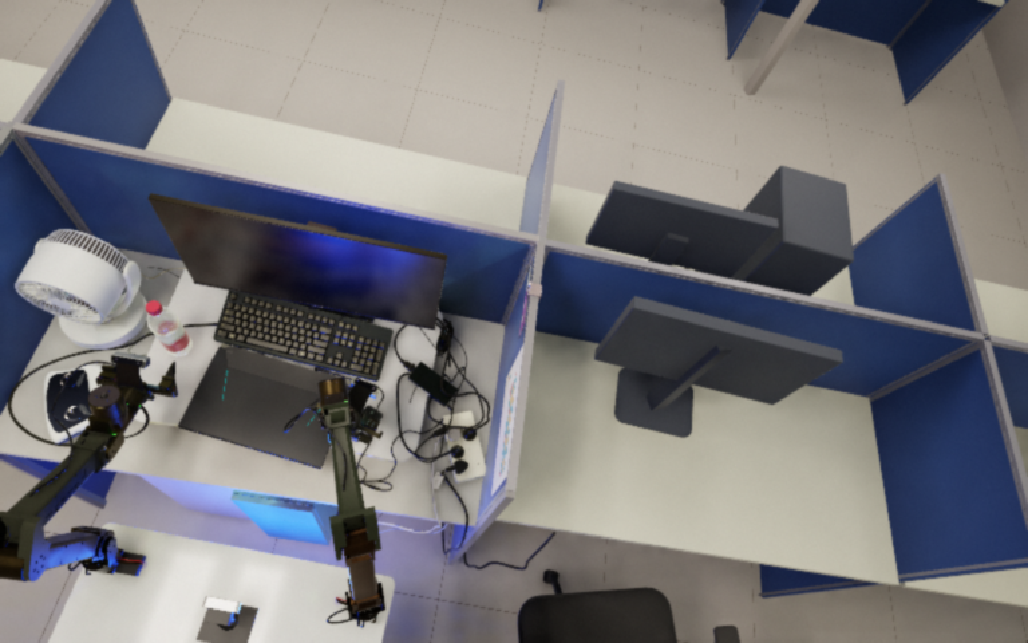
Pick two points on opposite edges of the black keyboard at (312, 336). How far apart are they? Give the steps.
True size ≈ 44.8 cm
Edge pixels: (221, 313), (386, 355)
Apparent size = √((386 − 221)² + (355 − 313)²) = 170 px
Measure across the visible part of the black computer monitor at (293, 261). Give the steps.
True size ≈ 61.2 cm
Edge pixels: (167, 233), (440, 294)
Apparent size = √((440 − 167)² + (294 − 233)²) = 280 px
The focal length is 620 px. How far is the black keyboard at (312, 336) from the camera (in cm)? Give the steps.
Depth = focal length × true size ÷ apparent size = 620 × 44.8 ÷ 170 = 163.4 cm
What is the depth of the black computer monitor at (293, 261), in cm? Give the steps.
Depth = focal length × true size ÷ apparent size = 620 × 61.2 ÷ 280 = 135.5 cm
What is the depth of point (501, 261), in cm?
160.6
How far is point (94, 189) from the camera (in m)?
1.545
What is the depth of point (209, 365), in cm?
159.2
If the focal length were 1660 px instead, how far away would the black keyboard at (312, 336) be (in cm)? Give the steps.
Depth = focal length × true size ÷ apparent size = 1660 × 44.8 ÷ 170 = 437.5 cm
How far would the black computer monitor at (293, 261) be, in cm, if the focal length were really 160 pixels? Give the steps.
Depth = focal length × true size ÷ apparent size = 160 × 61.2 ÷ 280 = 35.0 cm
